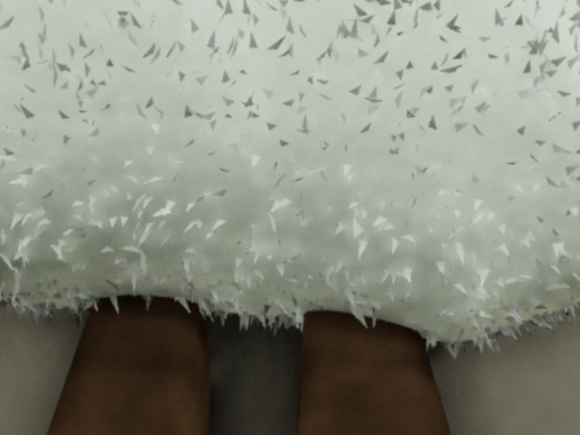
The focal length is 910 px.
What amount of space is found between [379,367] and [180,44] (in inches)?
1.38

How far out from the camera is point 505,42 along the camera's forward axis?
0.262 ft

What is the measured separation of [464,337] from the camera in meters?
0.09

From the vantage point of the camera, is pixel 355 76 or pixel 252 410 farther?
pixel 252 410

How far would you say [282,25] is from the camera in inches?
3.11

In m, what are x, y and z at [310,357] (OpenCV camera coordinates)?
(0.002, 0.013, 0.087)

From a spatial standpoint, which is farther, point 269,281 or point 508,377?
point 508,377

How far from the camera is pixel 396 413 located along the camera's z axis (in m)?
0.08

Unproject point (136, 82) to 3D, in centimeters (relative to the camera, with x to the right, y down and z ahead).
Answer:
(-1.3, -1.2, 7.9)

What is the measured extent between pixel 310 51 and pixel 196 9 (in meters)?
0.01

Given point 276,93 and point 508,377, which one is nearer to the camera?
point 276,93

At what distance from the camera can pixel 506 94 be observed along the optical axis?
7.9cm

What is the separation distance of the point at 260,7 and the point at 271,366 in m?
0.05

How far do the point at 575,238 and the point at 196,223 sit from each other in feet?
0.11

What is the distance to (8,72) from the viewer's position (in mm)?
81

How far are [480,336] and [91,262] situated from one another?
3.7 centimetres

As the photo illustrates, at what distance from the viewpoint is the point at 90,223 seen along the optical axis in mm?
82

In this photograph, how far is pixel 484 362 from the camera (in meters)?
0.11

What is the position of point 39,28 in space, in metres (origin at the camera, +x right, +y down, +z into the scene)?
(-0.022, -0.017, 0.081)

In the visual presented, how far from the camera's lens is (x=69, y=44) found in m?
0.08
